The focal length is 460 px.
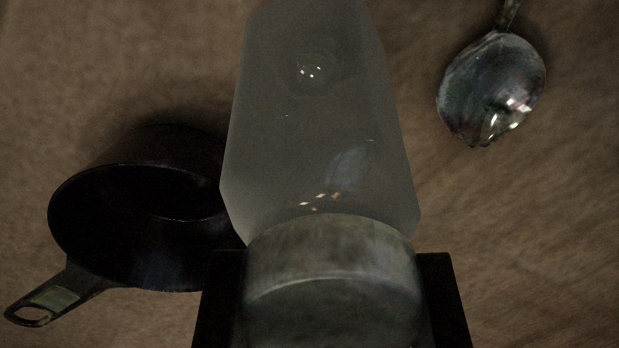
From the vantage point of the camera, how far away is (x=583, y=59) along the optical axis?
17.7 cm

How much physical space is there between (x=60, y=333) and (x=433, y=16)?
337 mm

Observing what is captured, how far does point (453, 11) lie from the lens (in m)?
0.164

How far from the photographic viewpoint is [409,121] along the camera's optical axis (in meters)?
0.199

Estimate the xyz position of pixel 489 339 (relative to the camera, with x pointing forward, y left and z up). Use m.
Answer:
(0.348, -0.135, -0.124)

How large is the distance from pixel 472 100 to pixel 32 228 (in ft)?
0.774

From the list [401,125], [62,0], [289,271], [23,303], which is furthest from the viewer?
[23,303]

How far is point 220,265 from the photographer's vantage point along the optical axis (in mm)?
96

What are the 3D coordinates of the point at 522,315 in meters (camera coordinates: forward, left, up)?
(0.322, -0.147, -0.098)

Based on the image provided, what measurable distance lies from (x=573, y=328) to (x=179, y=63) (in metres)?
0.327

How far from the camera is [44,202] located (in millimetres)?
240

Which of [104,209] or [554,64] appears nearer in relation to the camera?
[554,64]

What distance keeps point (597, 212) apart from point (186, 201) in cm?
21.2

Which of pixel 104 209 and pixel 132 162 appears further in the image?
pixel 104 209

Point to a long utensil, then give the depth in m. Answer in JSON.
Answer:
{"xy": [480, 81], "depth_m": 0.181}

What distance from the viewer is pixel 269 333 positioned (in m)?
0.097

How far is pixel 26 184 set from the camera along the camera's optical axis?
23.0cm

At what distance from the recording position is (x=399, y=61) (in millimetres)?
178
